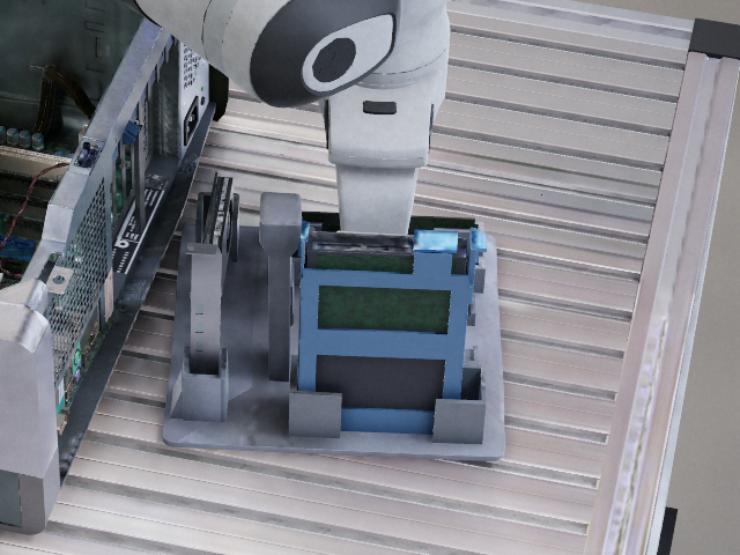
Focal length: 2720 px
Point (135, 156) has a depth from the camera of 1.78 m.
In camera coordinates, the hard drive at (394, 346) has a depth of 1.70 m.
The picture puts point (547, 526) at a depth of 1.72 m.
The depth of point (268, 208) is 1.71 m.
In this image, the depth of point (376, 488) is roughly 1.74 m.
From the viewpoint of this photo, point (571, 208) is 1.93 m away.
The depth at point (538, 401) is 1.79 m.
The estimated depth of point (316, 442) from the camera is 1.75 m.
